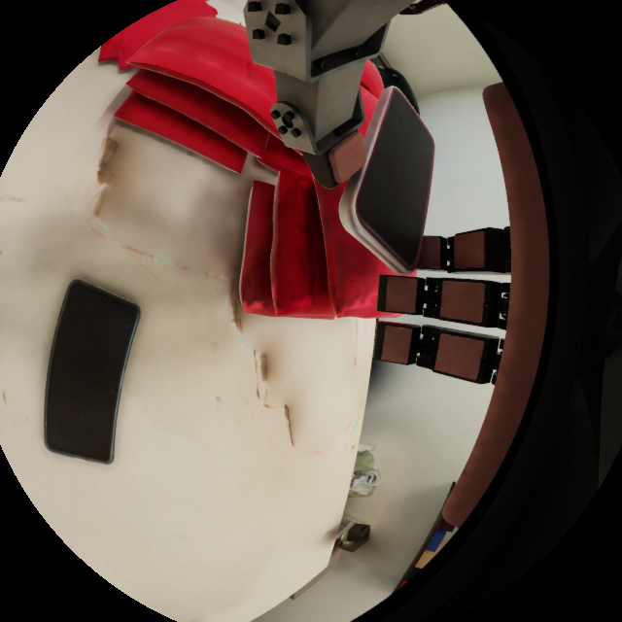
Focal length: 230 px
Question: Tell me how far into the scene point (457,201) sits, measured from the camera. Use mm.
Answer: Approximately 1451 mm.

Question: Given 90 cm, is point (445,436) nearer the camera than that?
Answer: No.

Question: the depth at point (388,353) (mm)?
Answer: Approximately 147 mm.

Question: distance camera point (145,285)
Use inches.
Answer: Approximately 7.5 in.

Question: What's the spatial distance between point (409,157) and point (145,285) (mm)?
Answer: Approximately 259 mm.

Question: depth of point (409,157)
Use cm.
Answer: Approximately 13.4 cm.

